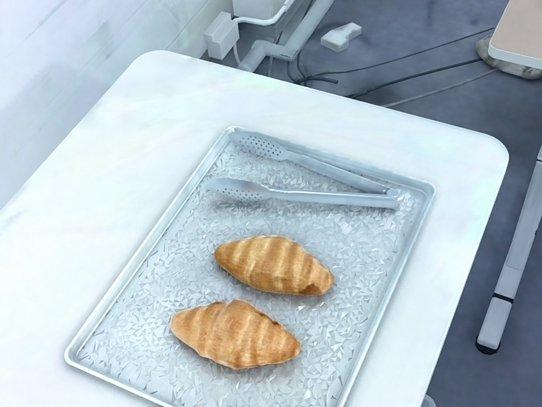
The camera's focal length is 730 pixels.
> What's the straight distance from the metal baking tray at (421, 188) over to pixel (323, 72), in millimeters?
Approximately 1610 mm.
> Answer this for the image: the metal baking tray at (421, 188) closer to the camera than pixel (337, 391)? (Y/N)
N.
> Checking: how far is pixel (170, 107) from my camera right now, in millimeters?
Approximately 1091 mm.
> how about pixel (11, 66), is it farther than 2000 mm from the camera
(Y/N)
N.
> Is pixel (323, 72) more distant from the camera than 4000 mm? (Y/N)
N.
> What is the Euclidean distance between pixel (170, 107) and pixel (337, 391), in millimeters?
Approximately 516 mm.
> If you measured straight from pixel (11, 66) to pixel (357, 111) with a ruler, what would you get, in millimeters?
Approximately 954 mm.
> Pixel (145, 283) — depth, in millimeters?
Approximately 884 mm.
